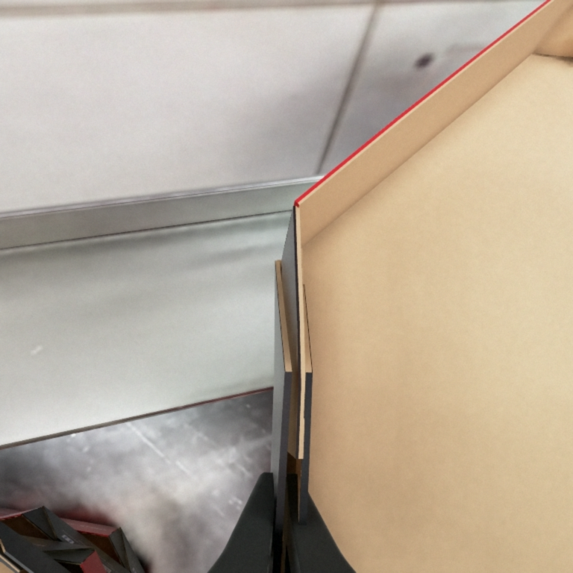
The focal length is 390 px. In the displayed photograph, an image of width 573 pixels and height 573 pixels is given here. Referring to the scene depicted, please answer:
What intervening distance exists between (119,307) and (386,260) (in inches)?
10.71

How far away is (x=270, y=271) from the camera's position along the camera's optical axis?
1.192 feet

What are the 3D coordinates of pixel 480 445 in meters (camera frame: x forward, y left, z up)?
(0.118, -0.059, -0.048)

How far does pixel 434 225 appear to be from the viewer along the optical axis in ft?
0.44

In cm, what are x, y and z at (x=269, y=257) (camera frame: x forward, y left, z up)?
(36.9, 1.6, 2.7)

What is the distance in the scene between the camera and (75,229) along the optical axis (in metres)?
0.34

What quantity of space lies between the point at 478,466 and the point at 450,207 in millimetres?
85

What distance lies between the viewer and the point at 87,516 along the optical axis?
419 mm

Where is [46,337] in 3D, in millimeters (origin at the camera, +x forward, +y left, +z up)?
(319, 196, -42)

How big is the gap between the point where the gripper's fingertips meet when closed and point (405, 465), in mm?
39

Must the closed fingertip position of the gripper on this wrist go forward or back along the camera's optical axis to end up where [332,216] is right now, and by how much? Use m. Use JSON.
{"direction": "forward", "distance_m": 0.023}

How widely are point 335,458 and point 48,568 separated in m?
0.30

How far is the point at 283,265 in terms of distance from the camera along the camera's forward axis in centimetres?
11.5

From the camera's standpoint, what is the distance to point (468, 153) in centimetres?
14.6

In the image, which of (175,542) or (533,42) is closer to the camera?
(533,42)

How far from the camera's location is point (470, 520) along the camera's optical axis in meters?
0.11

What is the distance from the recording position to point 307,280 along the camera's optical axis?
4.88 inches

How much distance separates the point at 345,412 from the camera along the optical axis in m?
0.12

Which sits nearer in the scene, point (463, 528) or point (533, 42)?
point (463, 528)

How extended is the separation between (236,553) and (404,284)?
0.09 meters

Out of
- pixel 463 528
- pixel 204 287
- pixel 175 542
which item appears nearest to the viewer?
pixel 463 528

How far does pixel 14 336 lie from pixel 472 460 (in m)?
0.34

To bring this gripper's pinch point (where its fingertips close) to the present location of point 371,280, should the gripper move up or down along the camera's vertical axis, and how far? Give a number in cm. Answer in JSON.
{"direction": "up", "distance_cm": 5.5}

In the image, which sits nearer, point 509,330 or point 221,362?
point 509,330

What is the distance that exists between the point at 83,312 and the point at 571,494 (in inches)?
13.21

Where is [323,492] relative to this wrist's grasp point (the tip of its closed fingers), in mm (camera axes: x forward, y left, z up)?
(10, -12, -5)

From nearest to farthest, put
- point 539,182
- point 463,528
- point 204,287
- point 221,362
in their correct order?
point 463,528, point 539,182, point 221,362, point 204,287
